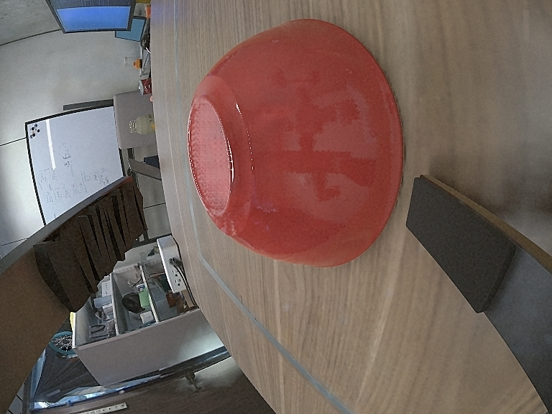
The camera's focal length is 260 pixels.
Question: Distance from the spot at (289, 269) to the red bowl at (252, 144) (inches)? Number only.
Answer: 5.0

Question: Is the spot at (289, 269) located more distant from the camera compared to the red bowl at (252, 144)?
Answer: Yes

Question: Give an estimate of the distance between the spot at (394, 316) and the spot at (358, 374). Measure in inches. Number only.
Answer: 2.8

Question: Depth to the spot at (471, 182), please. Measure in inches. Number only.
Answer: 3.1

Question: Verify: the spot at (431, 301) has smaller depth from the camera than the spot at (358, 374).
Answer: Yes

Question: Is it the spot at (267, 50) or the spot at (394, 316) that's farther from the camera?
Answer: spot at (394, 316)

